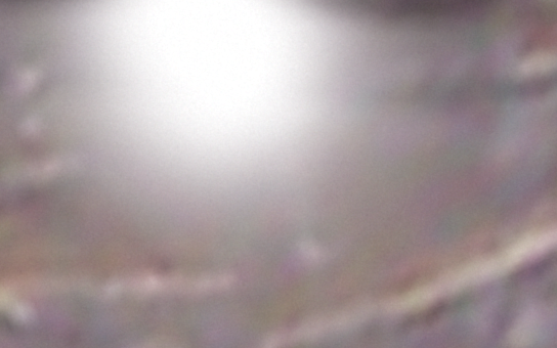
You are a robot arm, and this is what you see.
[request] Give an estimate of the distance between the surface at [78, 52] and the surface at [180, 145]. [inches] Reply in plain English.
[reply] Close to 0.7 in.
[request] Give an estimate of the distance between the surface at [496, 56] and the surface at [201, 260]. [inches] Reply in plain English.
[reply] Close to 1.9 in.
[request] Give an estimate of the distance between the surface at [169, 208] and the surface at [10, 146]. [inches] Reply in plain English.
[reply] Close to 0.9 in.
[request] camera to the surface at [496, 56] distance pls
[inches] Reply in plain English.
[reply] 6.7 in or so.
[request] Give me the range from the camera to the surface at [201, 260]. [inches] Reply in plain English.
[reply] 6.9 in from the camera.
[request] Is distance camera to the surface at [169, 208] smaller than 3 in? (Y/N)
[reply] N
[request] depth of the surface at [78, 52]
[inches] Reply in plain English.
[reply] The surface at [78, 52] sits about 6.5 in away.
